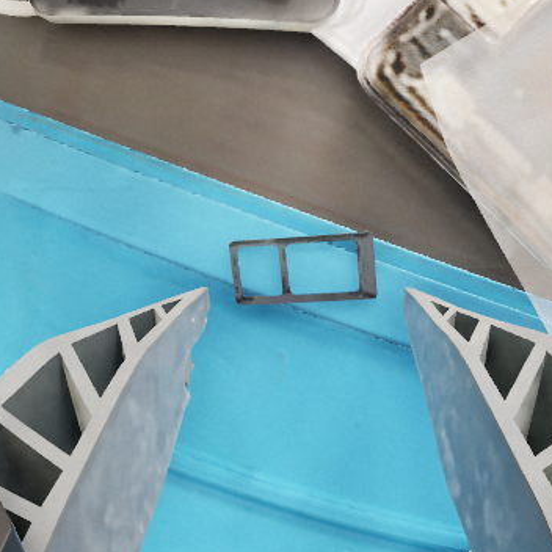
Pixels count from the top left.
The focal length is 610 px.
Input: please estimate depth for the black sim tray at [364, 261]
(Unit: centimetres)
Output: 13 cm
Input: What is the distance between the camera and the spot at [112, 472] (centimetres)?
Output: 7 cm
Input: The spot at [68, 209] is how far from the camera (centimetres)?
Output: 13 cm
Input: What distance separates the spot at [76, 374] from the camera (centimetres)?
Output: 8 cm
